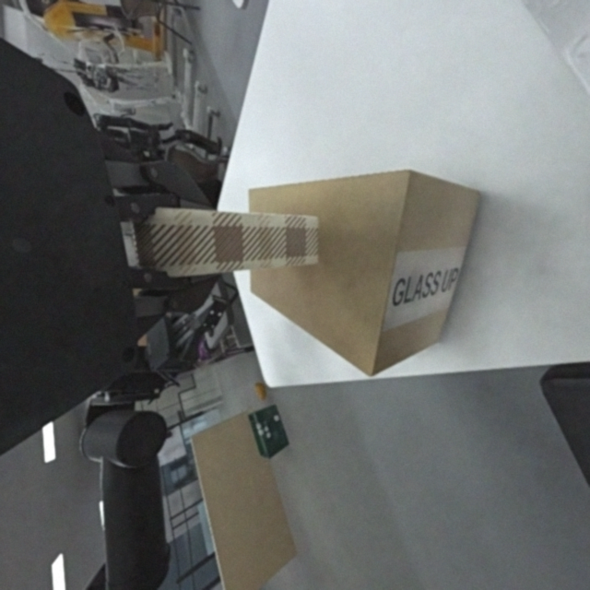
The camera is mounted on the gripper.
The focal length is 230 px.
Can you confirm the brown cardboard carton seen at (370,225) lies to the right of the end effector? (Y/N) Y
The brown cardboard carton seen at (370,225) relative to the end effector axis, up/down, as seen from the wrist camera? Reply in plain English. 1.1 cm up in the wrist view.
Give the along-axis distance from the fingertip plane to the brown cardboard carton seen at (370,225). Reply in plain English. 1.5 cm forward.
